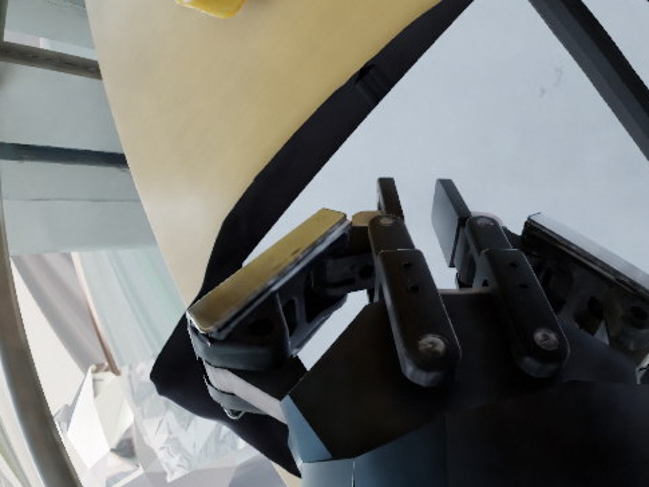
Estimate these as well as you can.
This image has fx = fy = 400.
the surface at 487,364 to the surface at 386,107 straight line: 7 inches
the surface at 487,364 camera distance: 3 inches
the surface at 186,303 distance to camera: 15 inches
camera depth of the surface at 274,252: 4 inches
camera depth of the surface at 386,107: 9 inches
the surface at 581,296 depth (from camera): 4 inches
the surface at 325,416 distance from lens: 3 inches
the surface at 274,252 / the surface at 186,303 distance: 12 inches
